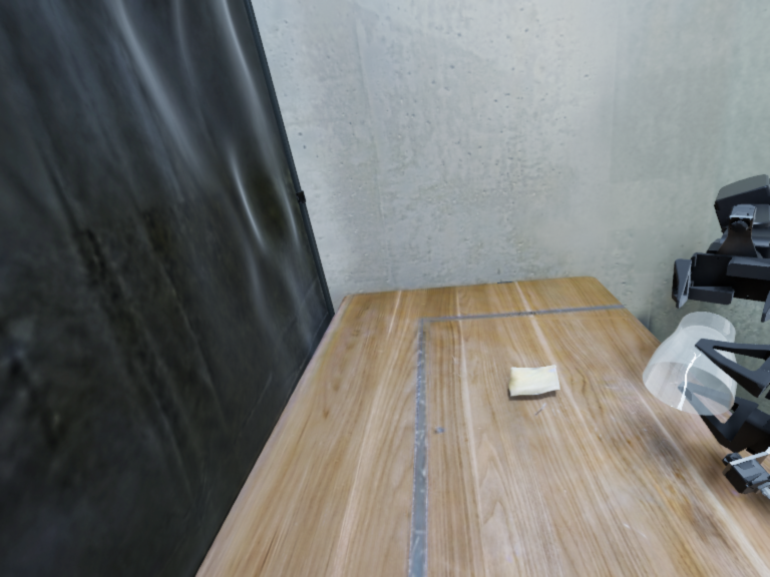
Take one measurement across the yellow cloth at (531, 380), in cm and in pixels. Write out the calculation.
True size ≈ 8.3 cm
Opposite edges: (509, 382), (558, 378)
Size in pixels = sqrt((558 - 509)^2 + (382 - 378)^2) = 49 px
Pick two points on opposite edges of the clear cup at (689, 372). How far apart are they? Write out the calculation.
True size ≈ 12.3 cm
Opposite edges: (689, 313), (689, 412)
Size in pixels = 412 - 313 = 99 px
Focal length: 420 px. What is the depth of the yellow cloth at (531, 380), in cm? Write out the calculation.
Depth = focal length * true size / size in pixels = 420 * 8.3 / 49 = 71.1 cm
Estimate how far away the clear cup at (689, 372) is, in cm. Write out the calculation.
Depth = focal length * true size / size in pixels = 420 * 12.3 / 99 = 52.2 cm
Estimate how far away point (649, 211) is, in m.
1.134
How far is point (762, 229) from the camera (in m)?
0.665
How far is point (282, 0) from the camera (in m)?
1.070
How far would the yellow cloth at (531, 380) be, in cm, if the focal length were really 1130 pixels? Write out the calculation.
Depth = focal length * true size / size in pixels = 1130 * 8.3 / 49 = 191.4 cm
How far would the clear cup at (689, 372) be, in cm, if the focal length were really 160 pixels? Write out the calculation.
Depth = focal length * true size / size in pixels = 160 * 12.3 / 99 = 19.9 cm
